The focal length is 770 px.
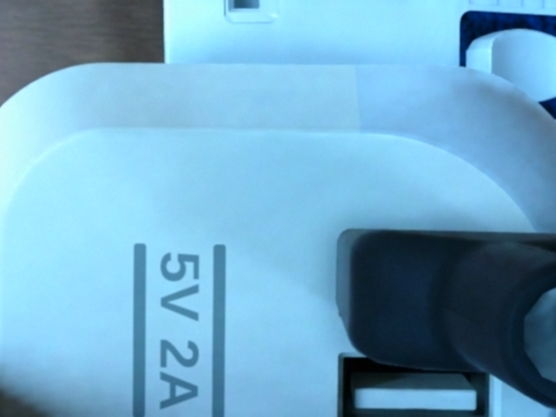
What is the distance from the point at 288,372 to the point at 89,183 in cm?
2.4

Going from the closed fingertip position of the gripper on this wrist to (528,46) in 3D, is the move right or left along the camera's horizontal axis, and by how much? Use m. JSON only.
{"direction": "right", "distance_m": 0.036}

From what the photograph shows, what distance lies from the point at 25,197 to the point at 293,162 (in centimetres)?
2.3

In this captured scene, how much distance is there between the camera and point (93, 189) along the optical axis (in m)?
0.067

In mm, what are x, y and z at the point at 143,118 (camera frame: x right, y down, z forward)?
(-12, -8, 68)

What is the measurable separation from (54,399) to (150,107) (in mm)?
27

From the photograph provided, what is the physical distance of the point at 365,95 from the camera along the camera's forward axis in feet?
0.233

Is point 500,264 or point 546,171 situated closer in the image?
point 500,264

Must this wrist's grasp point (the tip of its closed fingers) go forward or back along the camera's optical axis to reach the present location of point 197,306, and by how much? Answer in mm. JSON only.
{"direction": "back", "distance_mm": 26}

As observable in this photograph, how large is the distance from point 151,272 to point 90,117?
15 millimetres

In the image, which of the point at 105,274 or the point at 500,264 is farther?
the point at 105,274

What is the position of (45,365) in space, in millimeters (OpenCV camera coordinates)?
(-20, 14, 67)

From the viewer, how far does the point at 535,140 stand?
0.233 ft

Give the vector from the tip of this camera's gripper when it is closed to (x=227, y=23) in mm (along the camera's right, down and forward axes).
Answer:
(-8, -37, 20)

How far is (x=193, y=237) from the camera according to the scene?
0.218 ft

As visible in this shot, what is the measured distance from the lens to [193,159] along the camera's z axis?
0.066 metres

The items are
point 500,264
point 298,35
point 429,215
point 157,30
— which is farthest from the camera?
point 157,30

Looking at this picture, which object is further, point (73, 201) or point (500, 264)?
point (73, 201)

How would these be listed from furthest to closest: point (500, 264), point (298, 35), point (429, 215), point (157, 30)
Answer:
point (157, 30)
point (298, 35)
point (429, 215)
point (500, 264)

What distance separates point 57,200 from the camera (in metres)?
0.067

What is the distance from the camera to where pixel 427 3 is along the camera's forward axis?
0.361ft

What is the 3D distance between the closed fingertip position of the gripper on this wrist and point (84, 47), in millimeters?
71

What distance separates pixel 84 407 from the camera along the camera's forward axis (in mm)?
67

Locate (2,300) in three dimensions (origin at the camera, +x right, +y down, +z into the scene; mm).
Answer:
(-24, 8, 67)

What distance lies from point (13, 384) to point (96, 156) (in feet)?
0.069

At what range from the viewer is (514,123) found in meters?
0.071
